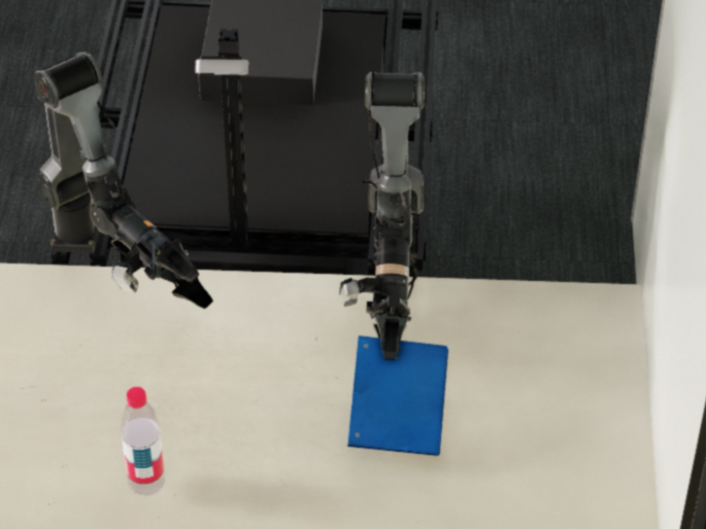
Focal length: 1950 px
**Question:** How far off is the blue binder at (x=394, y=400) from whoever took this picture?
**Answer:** Maybe 3.25 m.

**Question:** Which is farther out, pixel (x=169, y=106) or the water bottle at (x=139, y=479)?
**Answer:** I think pixel (x=169, y=106).

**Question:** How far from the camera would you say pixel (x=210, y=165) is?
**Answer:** Maybe 3.80 m.

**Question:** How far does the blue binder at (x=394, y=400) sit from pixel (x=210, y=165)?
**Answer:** Close to 0.78 m.

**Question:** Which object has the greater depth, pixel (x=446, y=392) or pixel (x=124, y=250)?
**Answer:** Pixel (x=124, y=250) is further away.

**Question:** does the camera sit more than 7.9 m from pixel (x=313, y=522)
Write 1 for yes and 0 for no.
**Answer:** 0

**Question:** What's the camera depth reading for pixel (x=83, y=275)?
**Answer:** I'd say 3.57 m.

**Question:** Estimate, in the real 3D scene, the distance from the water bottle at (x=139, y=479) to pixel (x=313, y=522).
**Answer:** Just about 0.29 m.

